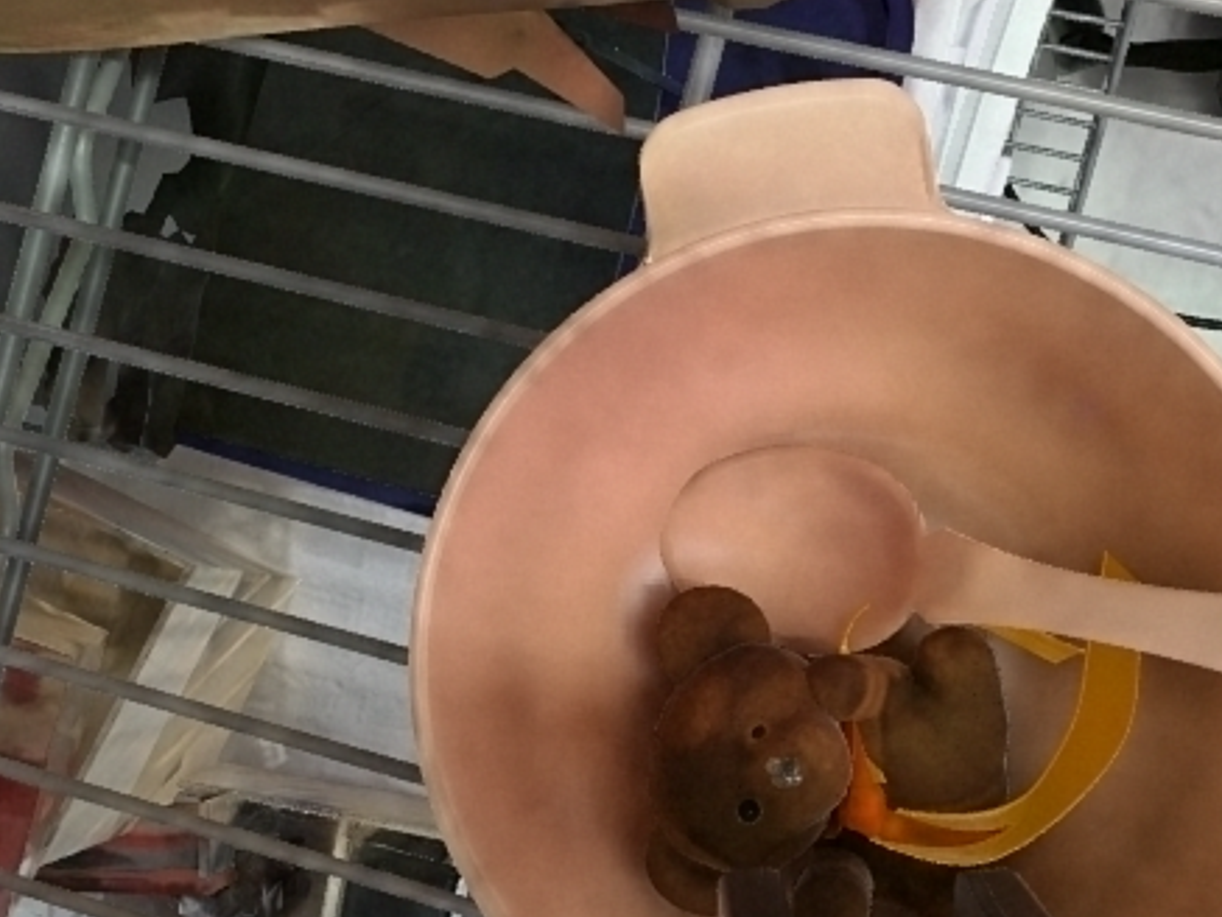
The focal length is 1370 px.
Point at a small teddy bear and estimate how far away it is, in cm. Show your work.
Location: (753, 753)
Endpoints: (651, 750), (1073, 805)
Size in the image = √((1073 - 651)² + (805 - 750)²) = 426 px
Actual size ≈ 6.1 cm
Depth = focal length × actual size / size in the image = 1370 × 6.1 / 426 = 19.6 cm
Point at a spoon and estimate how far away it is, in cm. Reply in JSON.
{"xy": [837, 513], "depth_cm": 22.2}
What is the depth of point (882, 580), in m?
0.22
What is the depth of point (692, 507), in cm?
22.9
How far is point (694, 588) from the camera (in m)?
0.22
